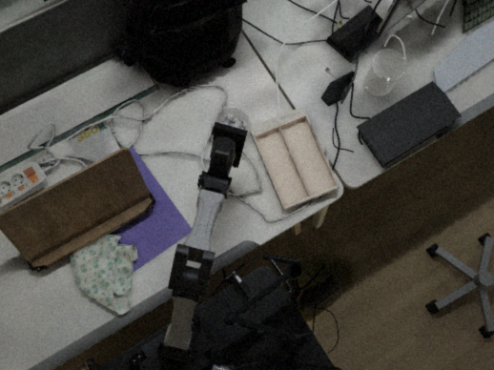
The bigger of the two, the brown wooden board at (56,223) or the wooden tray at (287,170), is the brown wooden board.
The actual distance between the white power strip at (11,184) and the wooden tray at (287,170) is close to 0.83 m.
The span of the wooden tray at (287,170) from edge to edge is 0.19 m.
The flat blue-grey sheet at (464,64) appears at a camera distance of 2.16 m.
